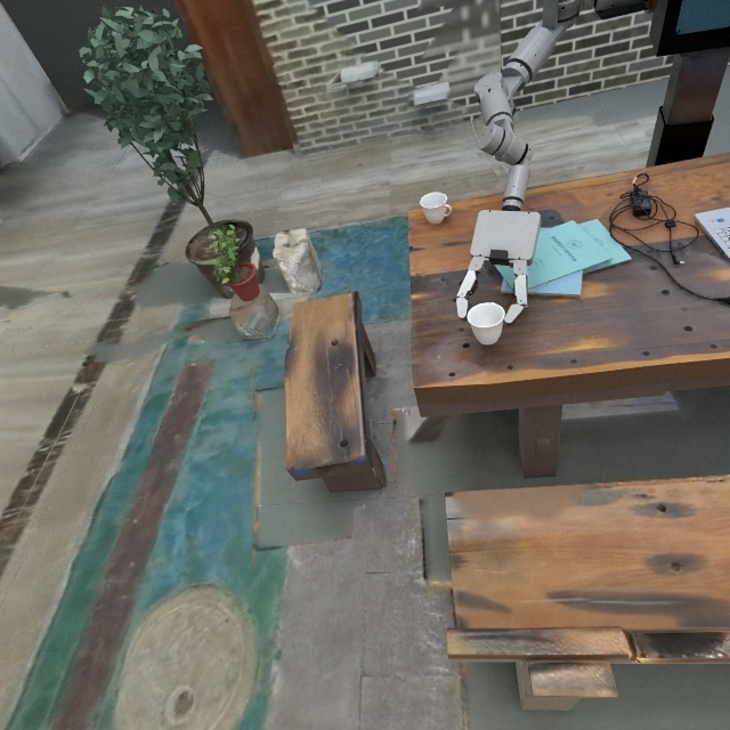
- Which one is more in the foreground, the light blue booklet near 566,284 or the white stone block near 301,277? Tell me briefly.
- The light blue booklet is nearer.
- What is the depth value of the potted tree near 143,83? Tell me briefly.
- Depth: 1.90 metres.
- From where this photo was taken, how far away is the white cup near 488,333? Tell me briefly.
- I'd say 1.20 metres.
